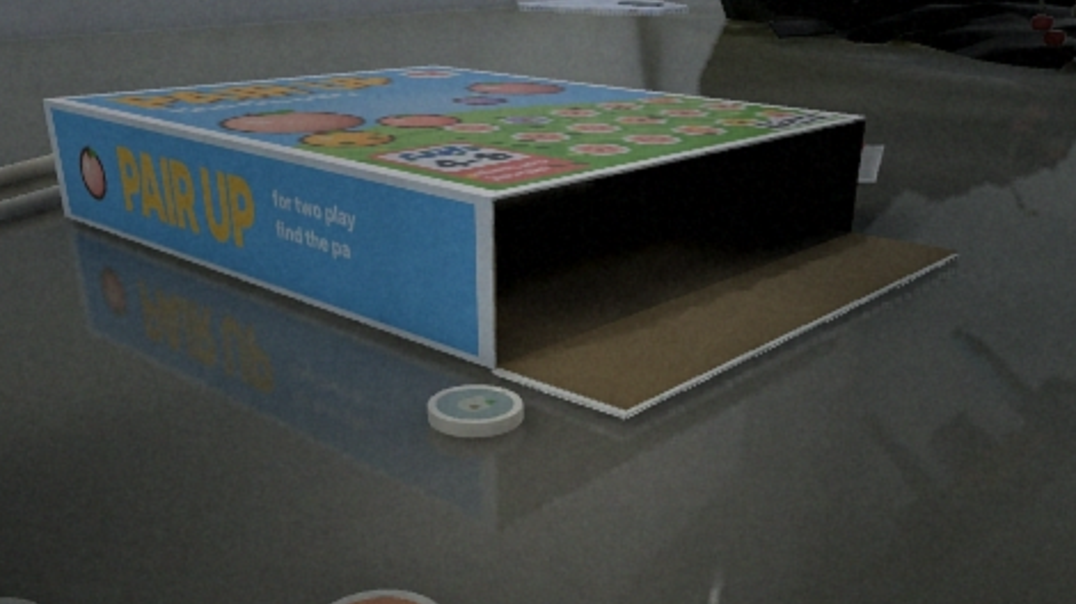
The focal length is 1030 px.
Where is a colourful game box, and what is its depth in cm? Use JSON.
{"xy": [639, 211], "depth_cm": 32.7}
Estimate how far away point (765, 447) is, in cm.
17.9
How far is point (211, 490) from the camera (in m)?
0.161
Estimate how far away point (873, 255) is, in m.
0.284
